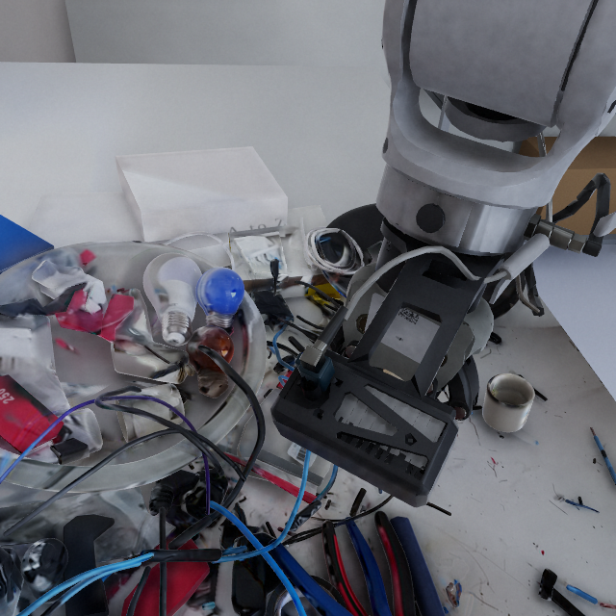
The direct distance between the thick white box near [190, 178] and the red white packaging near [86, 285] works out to 20.8 cm.
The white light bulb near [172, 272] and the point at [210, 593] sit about 29.4 cm from each other.
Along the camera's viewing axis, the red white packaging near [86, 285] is 59.4 cm out.
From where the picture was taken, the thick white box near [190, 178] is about 72.9 cm away.
